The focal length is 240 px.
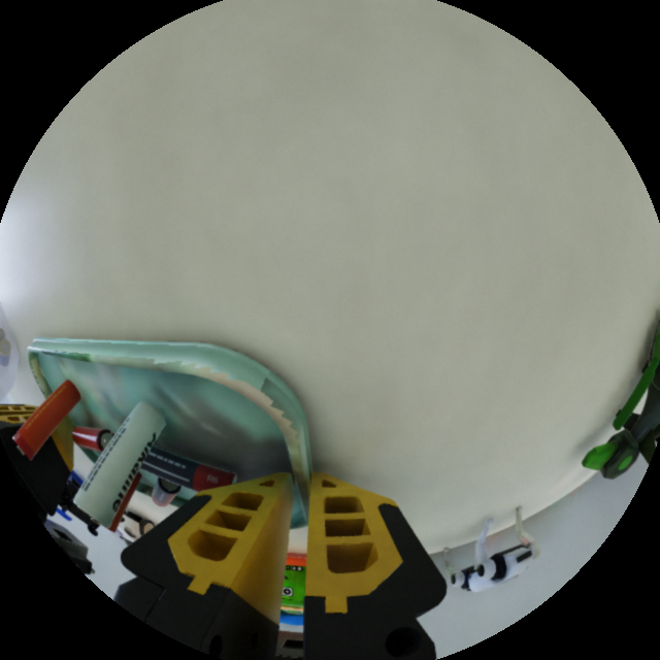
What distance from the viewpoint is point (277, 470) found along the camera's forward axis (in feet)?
0.265

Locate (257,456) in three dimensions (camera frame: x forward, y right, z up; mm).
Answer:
(77, -27, -46)

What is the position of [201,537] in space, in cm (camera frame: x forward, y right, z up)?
(3.7, -3.2, -5.2)

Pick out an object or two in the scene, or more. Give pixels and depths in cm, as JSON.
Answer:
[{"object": "white black toy", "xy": [480, 550], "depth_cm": 12.3}, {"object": "battery", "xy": [67, 396], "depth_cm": 6.2}]

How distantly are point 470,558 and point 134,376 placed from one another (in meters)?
0.444

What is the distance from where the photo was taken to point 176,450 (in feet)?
0.262

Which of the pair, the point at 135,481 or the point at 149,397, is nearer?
the point at 149,397

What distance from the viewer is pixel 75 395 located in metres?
0.067

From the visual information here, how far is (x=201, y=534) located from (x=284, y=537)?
0.116 feet

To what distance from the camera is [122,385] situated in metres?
0.065

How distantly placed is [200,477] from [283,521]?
1.50 inches

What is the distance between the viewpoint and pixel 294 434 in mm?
60

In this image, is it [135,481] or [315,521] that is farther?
[135,481]

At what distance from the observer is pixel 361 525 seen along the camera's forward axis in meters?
0.050

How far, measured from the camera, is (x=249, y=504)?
0.062 metres

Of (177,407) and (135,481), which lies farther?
(135,481)

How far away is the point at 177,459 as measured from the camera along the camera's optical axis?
7.6cm
